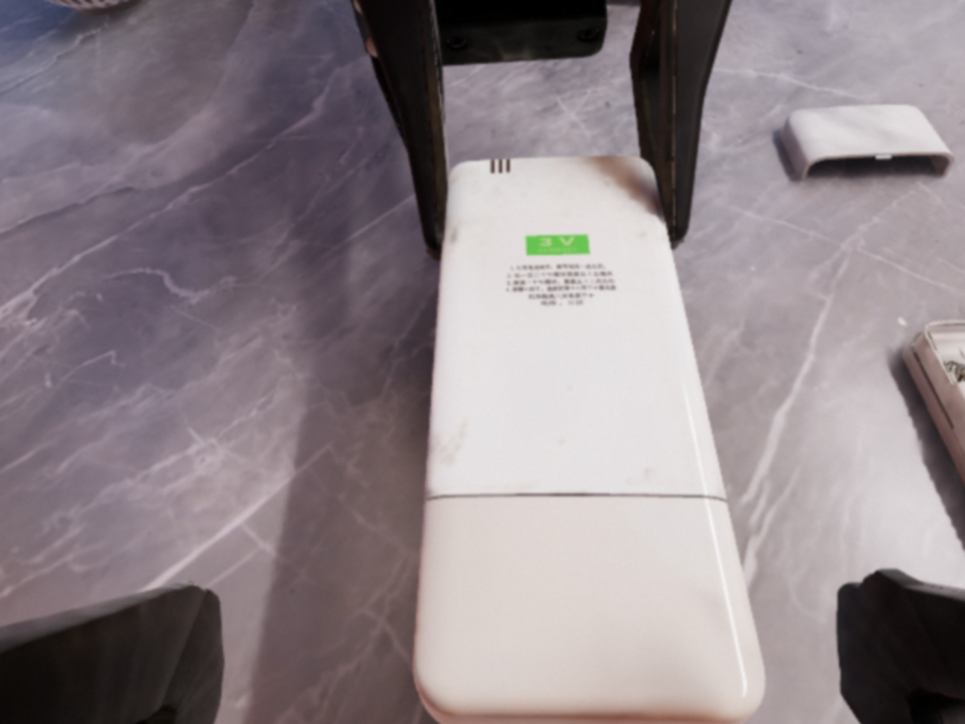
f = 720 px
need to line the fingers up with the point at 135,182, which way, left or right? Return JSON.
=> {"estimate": "left"}
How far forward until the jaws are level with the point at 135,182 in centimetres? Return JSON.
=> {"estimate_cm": 22}
